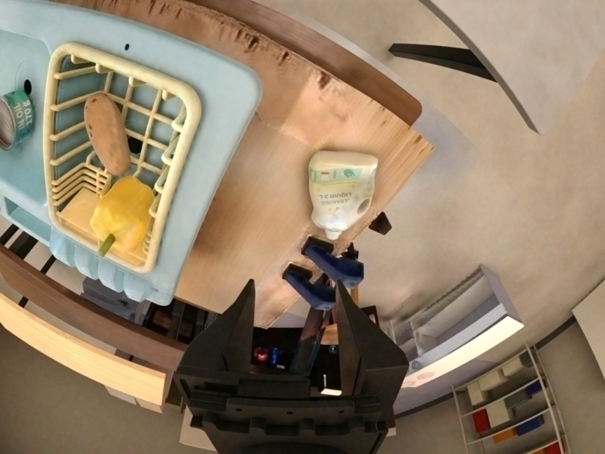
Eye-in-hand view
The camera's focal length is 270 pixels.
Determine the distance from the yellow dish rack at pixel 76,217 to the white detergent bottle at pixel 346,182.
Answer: 26.2 cm.
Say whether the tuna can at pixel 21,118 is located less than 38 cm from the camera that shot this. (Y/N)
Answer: Y.
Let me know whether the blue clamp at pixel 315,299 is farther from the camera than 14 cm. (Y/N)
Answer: Y.
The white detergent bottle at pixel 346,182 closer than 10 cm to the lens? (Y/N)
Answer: N.
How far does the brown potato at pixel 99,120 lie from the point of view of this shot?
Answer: 15.3 cm.
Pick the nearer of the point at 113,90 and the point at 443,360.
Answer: The point at 113,90.
